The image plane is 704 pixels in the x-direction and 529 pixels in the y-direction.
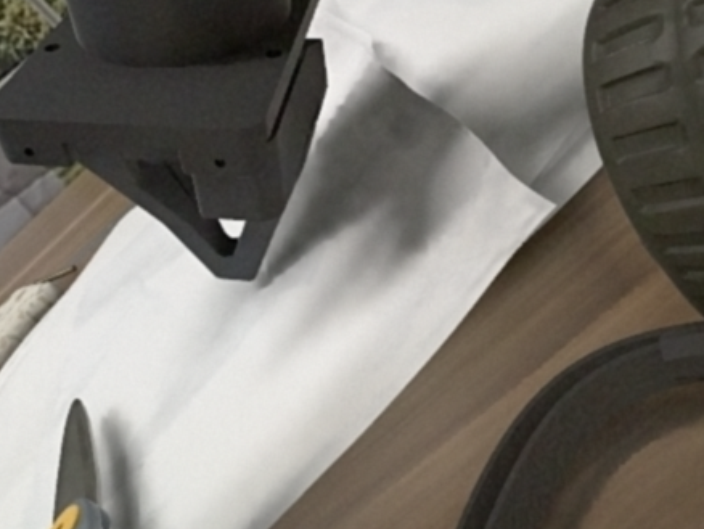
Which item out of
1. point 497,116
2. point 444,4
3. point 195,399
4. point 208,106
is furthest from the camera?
point 444,4

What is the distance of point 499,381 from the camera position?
173 mm

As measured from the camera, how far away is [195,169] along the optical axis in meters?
0.16

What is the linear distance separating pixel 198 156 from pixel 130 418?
15.8 cm

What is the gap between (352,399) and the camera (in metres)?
0.17

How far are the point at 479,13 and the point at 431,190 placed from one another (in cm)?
14.1

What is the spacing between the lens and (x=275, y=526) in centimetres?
19.1

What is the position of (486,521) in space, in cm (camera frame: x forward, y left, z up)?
(13.5, -2.4, -4.5)

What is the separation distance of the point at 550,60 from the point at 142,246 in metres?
0.26

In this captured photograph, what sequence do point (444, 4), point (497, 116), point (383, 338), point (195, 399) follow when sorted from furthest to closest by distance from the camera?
point (444, 4) > point (195, 399) > point (497, 116) > point (383, 338)

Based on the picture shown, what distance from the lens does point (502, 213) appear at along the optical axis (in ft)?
0.53

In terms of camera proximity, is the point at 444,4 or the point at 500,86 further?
the point at 444,4

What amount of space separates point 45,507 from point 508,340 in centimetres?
19.4

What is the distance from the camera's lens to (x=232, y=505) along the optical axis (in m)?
0.19

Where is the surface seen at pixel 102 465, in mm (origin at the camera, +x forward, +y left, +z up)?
(270, 92, -73)

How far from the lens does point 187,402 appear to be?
25.3 centimetres

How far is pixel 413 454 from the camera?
0.18 m

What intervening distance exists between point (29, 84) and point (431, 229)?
102mm

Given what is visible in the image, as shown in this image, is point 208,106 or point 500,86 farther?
point 500,86

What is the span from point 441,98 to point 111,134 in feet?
0.45

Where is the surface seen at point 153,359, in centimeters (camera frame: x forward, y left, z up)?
(30.1, 8.2, -3.9)

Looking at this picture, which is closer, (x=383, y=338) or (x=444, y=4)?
(x=383, y=338)

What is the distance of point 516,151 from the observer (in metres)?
0.21
